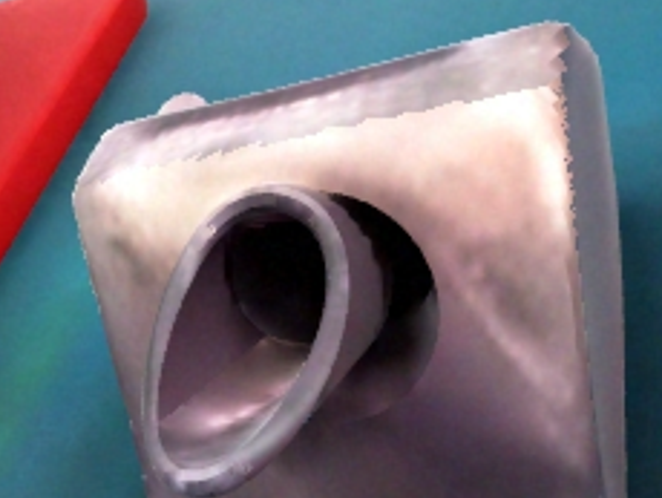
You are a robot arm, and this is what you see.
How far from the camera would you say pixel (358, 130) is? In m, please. 0.110 m
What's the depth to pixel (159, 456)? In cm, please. 8.9 cm
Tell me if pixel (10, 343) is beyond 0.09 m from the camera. Yes
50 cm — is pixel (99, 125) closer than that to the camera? Yes
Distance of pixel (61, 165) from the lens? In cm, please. 27.8 cm
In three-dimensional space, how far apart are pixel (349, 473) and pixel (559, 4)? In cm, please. 17.0 cm
